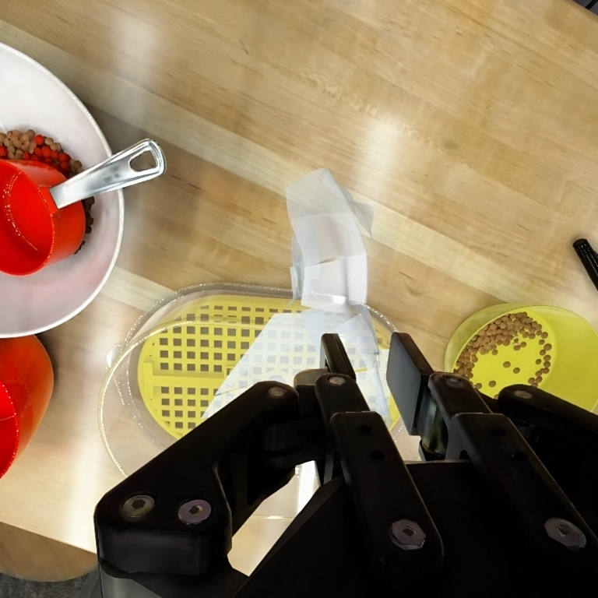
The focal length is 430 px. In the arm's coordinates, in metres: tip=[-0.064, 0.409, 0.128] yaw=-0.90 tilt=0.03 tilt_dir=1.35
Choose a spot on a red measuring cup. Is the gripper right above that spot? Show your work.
Red measuring cup: at (30, 188)
Going straight down, the gripper lands at: (337, 292)
Offset right in the picture ~ -0.209 m
Offset up in the picture ~ 0.051 m
Picture right, in the arm's axes = (cos(yaw), sin(yaw)) = (cos(-0.90), sin(-0.90)) = (0.622, -0.783)
Picture up, in the arm's axes = (-sin(yaw), cos(yaw)) = (0.783, 0.622)
Move = offset right * picture right + offset up * picture up = -0.209 * (0.622, -0.783) + 0.051 * (0.783, 0.622) = (-0.090, 0.195) m
Goal = tip + move = (-0.064, 0.409) + (-0.090, 0.195) = (-0.154, 0.604) m
Length of the move = sqrt((-0.090)**2 + 0.195**2) = 0.215 m
Lined up (within 0.02 m)? 0.215 >= 0.02, so no
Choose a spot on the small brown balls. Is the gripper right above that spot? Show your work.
Small brown balls: at (526, 325)
Going straight down, the gripper lands at: (337, 292)
Offset right in the picture ~ 0.167 m
Offset up in the picture ~ -0.043 m
Picture right, in the arm's axes = (cos(yaw), sin(yaw)) = (cos(-0.90), sin(-0.90)) = (0.622, -0.783)
Picture up, in the arm's axes = (-sin(yaw), cos(yaw)) = (0.783, 0.622)
Move = offset right * picture right + offset up * picture up = 0.167 * (0.622, -0.783) + (-0.043) * (0.783, 0.622) = (0.070, -0.158) m
Goal = tip + move = (-0.064, 0.409) + (0.070, -0.158) = (0.006, 0.251) m
Length of the move = sqrt(0.070**2 + (-0.158)**2) = 0.173 m
Lined up (within 0.02 m)? 0.173 >= 0.02, so no
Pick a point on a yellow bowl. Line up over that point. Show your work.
Yellow bowl: at (570, 362)
Going straight down, the gripper lands at: (337, 292)
Offset right in the picture ~ 0.203 m
Offset up in the picture ~ -0.071 m
Picture right, in the arm's axes = (cos(yaw), sin(yaw)) = (cos(-0.90), sin(-0.90)) = (0.622, -0.783)
Picture up, in the arm's axes = (-sin(yaw), cos(yaw)) = (0.783, 0.622)
Move = offset right * picture right + offset up * picture up = 0.203 * (0.622, -0.783) + (-0.071) * (0.783, 0.622) = (0.071, -0.203) m
Goal = tip + move = (-0.064, 0.409) + (0.071, -0.203) = (0.007, 0.206) m
Length of the move = sqrt(0.071**2 + (-0.203)**2) = 0.215 m
Lined up already (within 0.02 m)? 0.215 >= 0.02, so no
